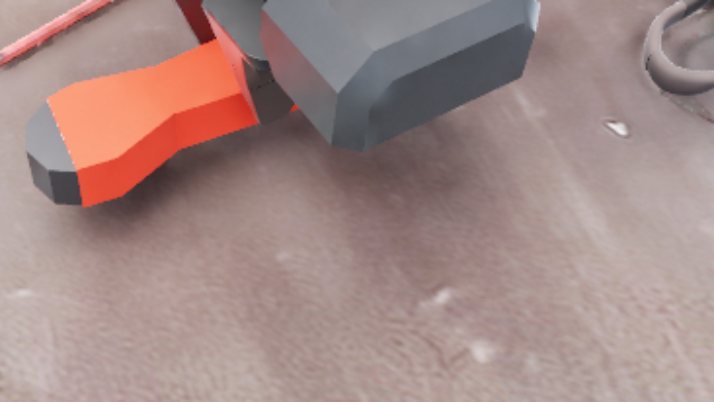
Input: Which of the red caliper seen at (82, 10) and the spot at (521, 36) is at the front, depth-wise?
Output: the spot at (521, 36)
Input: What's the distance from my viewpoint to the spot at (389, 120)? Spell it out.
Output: two hundred sixty-four millimetres
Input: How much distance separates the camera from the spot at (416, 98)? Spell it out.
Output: two hundred sixty-four millimetres
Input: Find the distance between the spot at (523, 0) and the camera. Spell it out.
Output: two hundred seventy millimetres
